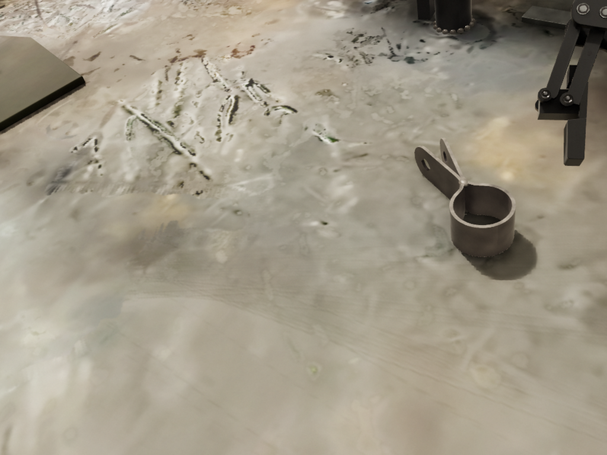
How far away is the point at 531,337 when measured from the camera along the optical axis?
1.073ft

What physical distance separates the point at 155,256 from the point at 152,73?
248 mm

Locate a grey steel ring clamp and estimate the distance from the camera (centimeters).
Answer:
[475, 237], 35.9 centimeters

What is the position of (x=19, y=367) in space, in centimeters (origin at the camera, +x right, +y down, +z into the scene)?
(-17.0, 8.4, 38.0)

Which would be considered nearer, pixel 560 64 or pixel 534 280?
pixel 560 64

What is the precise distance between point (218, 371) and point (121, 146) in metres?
0.252

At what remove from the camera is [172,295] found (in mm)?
397

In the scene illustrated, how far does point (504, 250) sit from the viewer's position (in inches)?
14.51

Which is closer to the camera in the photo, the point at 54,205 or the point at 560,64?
the point at 560,64

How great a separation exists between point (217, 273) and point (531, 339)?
191 millimetres

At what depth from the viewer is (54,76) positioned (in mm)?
618

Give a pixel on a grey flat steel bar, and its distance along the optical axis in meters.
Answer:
(546,21), 0.522 meters

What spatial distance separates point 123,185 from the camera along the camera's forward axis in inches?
19.19

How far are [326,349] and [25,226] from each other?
0.869 ft

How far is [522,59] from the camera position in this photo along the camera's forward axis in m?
0.501

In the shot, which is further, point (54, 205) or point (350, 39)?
point (350, 39)

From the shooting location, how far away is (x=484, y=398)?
0.309 m

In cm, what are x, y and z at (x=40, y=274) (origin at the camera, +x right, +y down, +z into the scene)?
(-18.1, 3.2, 43.4)

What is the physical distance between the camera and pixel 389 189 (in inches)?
16.77
